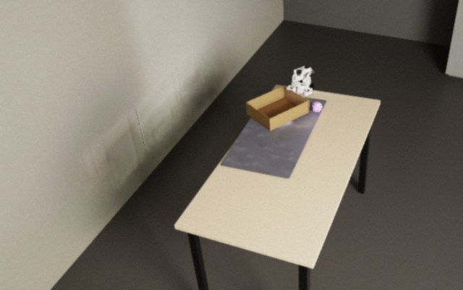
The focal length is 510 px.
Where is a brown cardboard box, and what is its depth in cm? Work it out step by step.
Pixel: (269, 114)
Edges: (253, 118), (302, 96)
Size in pixels = sqrt((302 - 253)**2 + (118 - 96)**2) = 54 px
Physical size ~ 33.7 cm
Depth = focal length * physical size / size in pixels = 510 * 33.7 / 54 = 318.3 cm
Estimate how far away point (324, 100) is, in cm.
323.3
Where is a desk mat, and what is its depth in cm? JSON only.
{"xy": [262, 149], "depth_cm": 287.6}
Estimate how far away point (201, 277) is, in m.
2.702
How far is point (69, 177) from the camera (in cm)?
310.9
